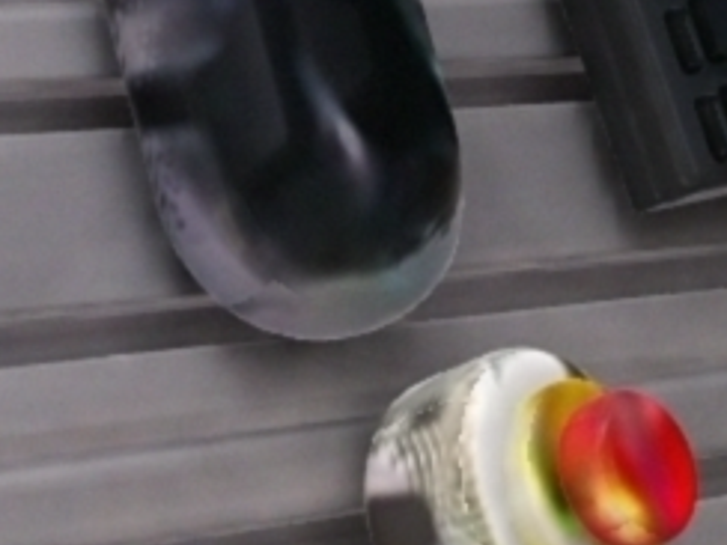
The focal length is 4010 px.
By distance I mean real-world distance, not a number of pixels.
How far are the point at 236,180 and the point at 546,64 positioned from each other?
0.398 feet

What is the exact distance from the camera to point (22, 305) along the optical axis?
0.664m

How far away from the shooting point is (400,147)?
0.690 meters

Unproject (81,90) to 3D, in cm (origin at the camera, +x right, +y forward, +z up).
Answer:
(-5.0, 70.4, 3.2)

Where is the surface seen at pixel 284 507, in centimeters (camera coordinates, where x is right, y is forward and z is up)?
(-1.4, 69.1, -4.1)

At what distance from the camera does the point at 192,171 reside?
0.680 meters

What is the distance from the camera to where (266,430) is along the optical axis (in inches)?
27.43

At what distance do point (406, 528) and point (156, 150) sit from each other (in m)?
0.078

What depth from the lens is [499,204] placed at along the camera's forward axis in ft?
2.474

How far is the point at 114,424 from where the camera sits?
670mm

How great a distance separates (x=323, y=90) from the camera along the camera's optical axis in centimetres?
68.1

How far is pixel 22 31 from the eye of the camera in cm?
68.3

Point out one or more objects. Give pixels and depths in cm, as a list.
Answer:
- computer mouse [338, 233]: 68.2 cm
- emergency stop button [508, 495]: 68.6 cm
